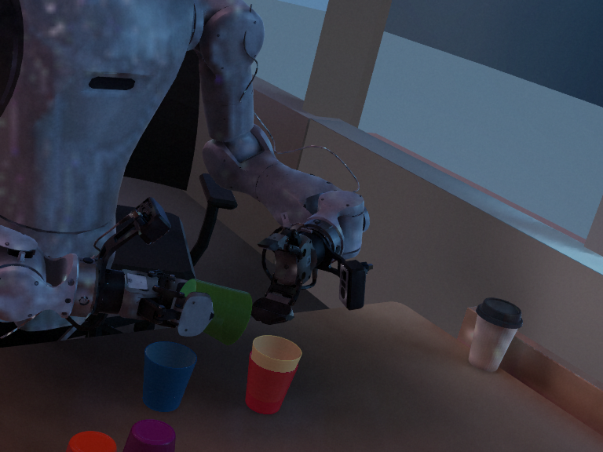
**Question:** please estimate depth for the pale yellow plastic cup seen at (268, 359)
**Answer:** Around 1.26 metres.

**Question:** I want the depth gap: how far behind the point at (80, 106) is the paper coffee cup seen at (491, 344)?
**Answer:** Around 0.40 metres.

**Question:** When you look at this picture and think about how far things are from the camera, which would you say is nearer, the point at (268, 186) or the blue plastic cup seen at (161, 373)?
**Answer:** The blue plastic cup seen at (161, 373).

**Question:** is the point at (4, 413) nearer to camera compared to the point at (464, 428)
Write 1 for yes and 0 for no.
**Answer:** 1

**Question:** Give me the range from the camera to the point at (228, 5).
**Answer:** Around 1.36 metres.

